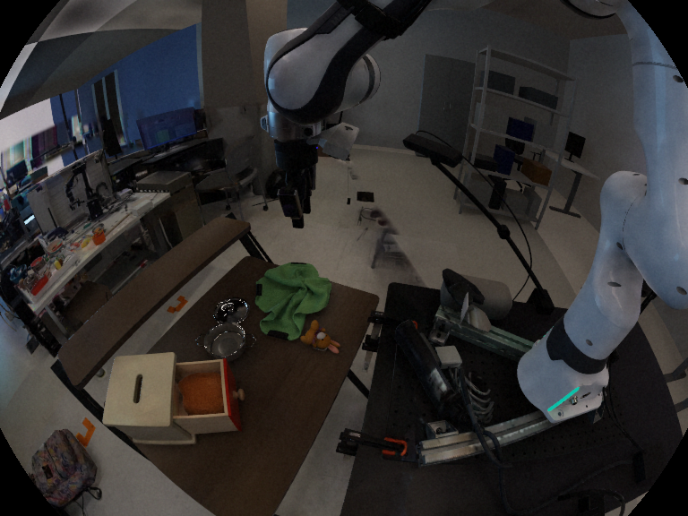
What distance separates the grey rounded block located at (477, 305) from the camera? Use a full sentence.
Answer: The range from the camera to the grey rounded block located at (477, 305) is 55.0 centimetres.
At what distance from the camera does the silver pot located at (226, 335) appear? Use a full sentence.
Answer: The silver pot located at (226, 335) is at a depth of 56.5 centimetres.
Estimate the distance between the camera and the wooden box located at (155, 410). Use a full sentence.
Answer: Seen from the camera, the wooden box located at (155, 410) lies at a depth of 29.9 centimetres.
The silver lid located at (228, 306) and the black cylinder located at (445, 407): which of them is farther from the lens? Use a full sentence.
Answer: Between the silver lid located at (228, 306) and the black cylinder located at (445, 407), the one lying at greater depth is the silver lid.
